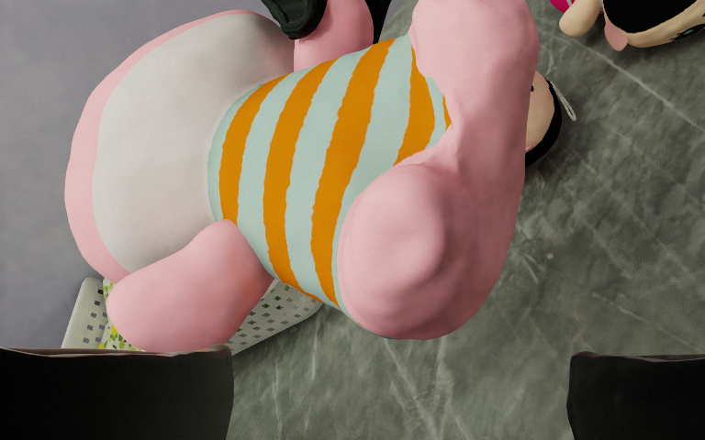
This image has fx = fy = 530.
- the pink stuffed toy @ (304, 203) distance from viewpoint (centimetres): 13.7
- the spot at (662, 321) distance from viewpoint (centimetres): 33.3
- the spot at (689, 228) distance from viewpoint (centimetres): 35.4
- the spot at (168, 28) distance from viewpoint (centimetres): 62.0
